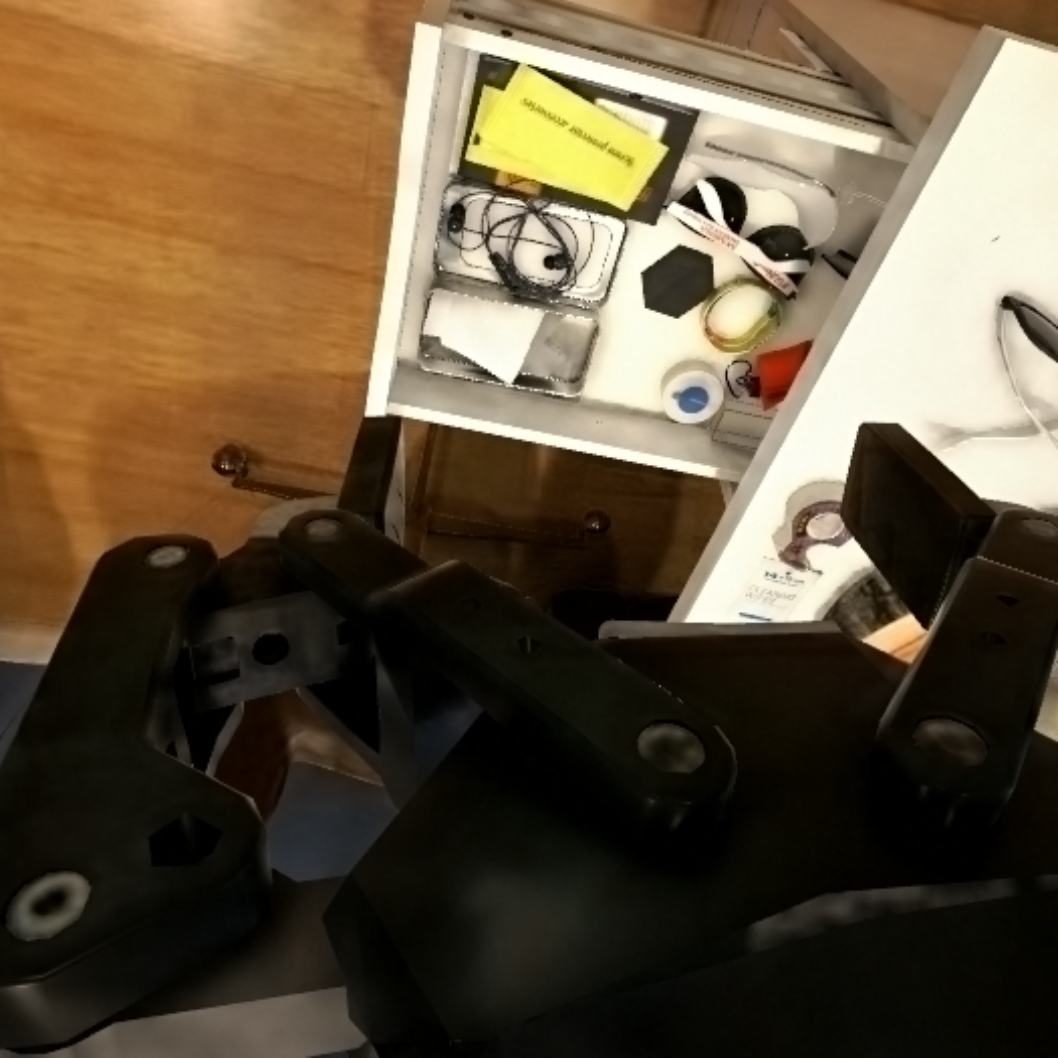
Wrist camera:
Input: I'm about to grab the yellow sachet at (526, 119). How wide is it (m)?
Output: 0.058
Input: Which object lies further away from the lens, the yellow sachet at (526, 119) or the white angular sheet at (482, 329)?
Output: white angular sheet
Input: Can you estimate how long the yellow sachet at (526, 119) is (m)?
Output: 0.128
